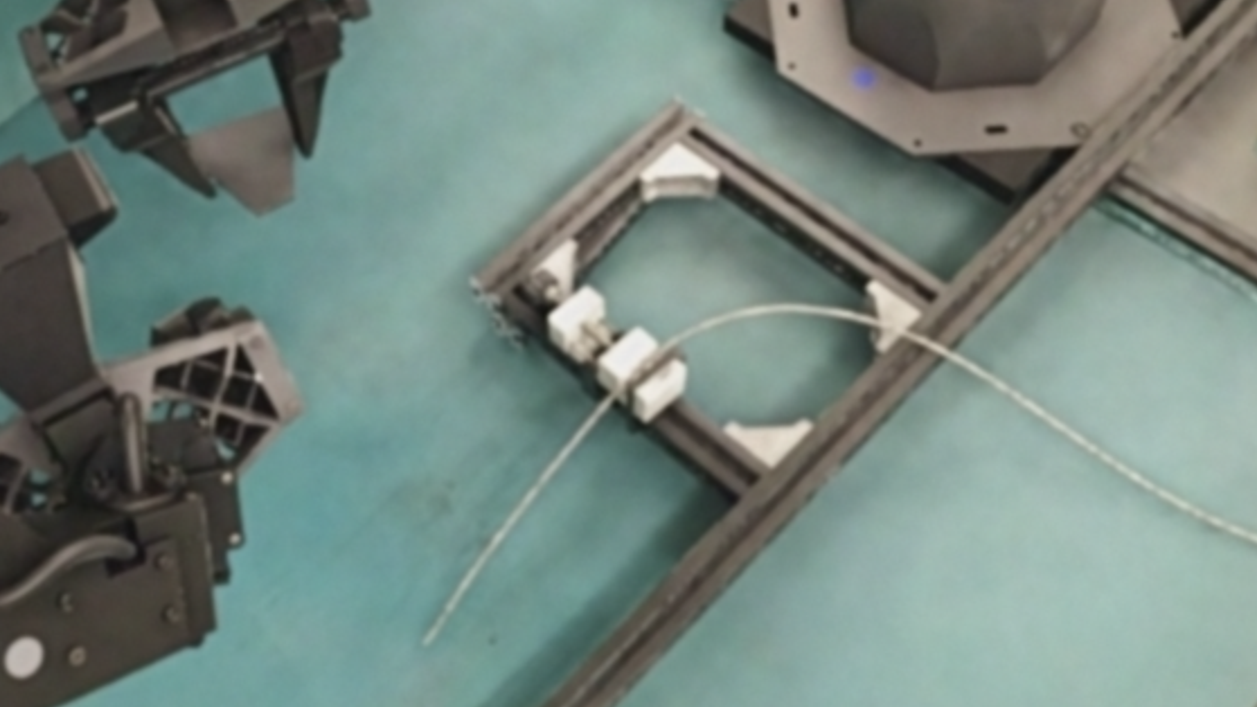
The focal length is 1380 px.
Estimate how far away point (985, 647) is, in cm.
61.2
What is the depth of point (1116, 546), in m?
0.626
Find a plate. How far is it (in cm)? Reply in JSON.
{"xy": [257, 151], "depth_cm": 69.7}
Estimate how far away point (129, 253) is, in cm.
77.6
